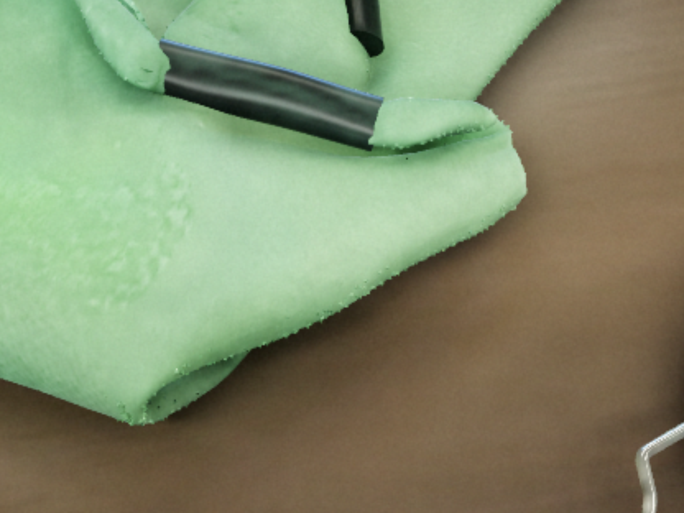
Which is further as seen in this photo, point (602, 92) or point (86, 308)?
point (602, 92)

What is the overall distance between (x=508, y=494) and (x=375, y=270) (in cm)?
5.3

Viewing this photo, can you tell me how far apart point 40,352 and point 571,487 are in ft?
0.353

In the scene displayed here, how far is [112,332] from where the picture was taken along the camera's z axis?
16.3 cm

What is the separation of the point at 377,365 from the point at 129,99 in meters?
0.078

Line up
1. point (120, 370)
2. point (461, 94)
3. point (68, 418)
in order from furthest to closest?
point (461, 94) > point (68, 418) > point (120, 370)

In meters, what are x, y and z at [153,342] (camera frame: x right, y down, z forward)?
(-0.033, 0.015, 0.161)

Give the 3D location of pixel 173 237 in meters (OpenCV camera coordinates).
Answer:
(-0.032, -0.004, 0.175)

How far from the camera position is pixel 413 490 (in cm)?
18.1

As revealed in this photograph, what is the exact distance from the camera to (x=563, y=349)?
0.642 feet

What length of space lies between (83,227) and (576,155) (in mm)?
115

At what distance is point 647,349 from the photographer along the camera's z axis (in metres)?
0.196

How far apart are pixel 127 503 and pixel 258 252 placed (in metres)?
0.057

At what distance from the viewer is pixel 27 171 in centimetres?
19.2

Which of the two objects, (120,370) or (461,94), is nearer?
(120,370)

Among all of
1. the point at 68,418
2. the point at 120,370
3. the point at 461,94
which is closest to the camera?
the point at 120,370

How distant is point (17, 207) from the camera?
0.607 feet

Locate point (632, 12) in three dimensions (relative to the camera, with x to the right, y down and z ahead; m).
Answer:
(0.075, -0.063, 0.238)

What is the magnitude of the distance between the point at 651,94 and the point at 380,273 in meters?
0.094

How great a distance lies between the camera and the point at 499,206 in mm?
191

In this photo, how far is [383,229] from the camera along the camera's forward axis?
0.179 metres

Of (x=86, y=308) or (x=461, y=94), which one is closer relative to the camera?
(x=86, y=308)

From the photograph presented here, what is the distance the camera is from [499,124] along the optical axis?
197mm
